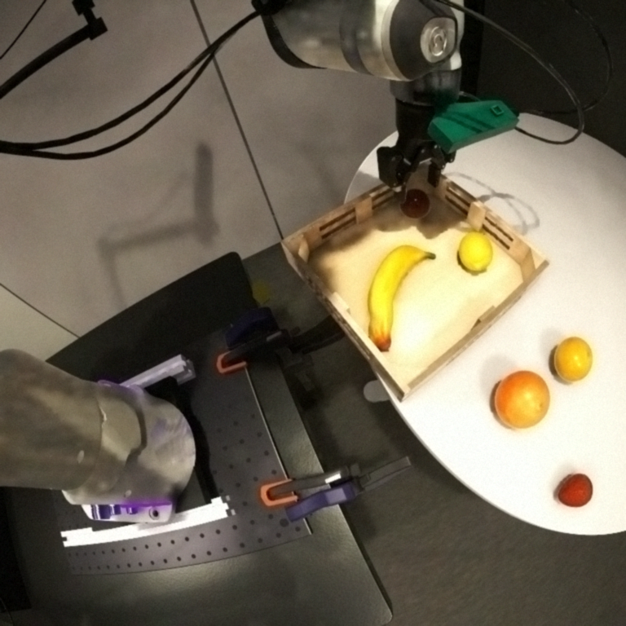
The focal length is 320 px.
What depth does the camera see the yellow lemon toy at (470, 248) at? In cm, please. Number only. 40.8
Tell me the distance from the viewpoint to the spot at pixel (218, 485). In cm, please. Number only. 35.1
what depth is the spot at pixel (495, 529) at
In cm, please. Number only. 79.5
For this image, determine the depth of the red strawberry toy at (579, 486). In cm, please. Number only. 24.6
